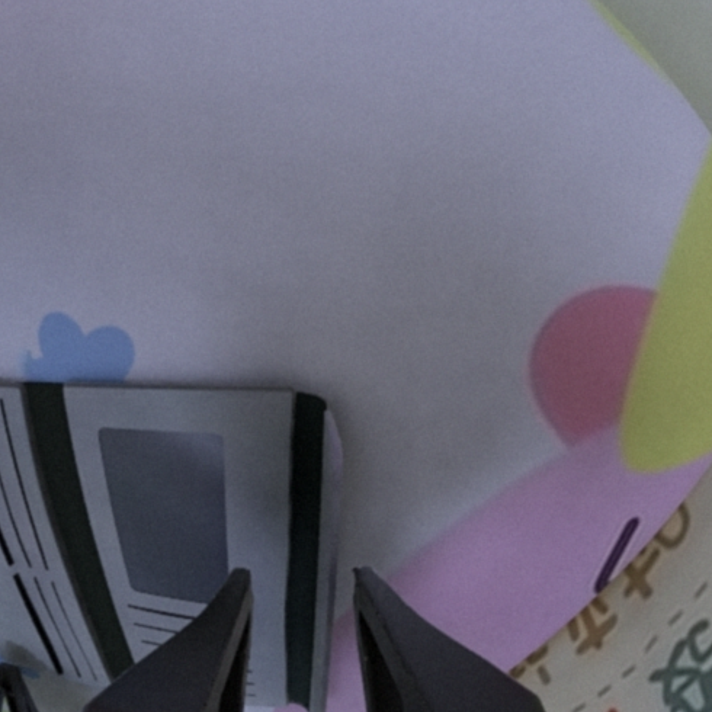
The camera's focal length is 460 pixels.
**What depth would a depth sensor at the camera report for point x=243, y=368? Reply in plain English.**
Point x=243, y=368 sits 15.3 cm from the camera.

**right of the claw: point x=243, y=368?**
No

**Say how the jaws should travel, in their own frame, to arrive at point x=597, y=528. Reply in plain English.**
Using the gripper's own axes, the move from the fingertips to point x=597, y=528 is 14.2 cm right, 2.6 cm down and 4.2 cm forward.

